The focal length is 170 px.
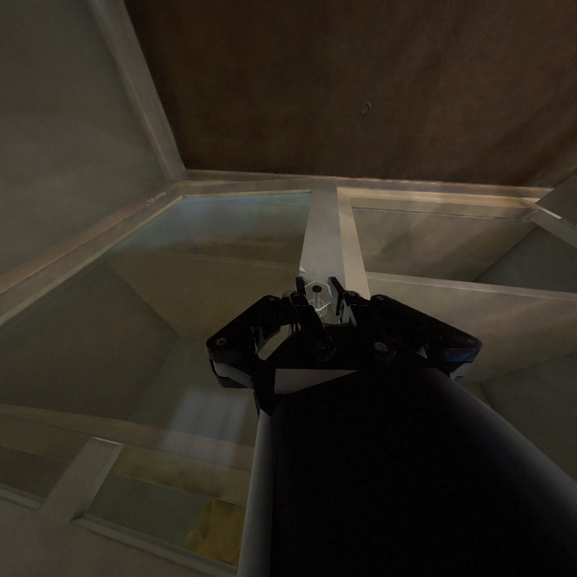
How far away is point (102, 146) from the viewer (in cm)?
37.2

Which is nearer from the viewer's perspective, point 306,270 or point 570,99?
point 306,270

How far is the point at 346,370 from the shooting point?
67 millimetres

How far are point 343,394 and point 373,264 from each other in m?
0.668

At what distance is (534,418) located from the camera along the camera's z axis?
420mm

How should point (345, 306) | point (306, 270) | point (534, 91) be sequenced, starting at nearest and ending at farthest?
1. point (345, 306)
2. point (306, 270)
3. point (534, 91)

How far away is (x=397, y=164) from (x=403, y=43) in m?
0.214

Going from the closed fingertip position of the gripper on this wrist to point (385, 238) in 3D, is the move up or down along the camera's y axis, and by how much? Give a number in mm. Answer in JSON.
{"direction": "up", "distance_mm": 158}

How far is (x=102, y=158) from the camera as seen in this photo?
0.374 m

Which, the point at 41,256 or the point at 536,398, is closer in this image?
the point at 41,256

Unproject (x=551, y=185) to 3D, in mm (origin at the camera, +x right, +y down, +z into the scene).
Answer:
(724, -283, 469)

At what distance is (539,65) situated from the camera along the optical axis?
0.339m

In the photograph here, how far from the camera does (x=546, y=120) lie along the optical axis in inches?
15.28

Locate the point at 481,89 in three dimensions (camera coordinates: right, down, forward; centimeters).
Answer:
(41.9, -43.3, 37.0)

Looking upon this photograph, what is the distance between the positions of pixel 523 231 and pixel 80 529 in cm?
90.4

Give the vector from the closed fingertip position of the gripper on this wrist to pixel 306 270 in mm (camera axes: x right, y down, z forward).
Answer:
(-4, -21, 46)

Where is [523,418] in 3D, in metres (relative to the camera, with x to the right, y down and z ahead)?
(0.607, 0.335, 0.440)

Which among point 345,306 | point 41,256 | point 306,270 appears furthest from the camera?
point 41,256

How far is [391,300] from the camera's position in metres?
0.118

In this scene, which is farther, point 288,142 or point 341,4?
point 288,142

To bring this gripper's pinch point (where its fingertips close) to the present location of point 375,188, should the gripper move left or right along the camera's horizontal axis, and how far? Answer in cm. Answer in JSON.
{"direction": "right", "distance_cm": 24.3}

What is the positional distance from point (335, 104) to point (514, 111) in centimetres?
40.1

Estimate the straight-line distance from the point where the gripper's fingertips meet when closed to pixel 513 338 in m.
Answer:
0.513

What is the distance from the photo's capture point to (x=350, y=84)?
39.1 cm

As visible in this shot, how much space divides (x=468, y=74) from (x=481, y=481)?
26.85 inches

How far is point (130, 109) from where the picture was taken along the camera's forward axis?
1.369 feet

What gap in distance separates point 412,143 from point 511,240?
0.403 m
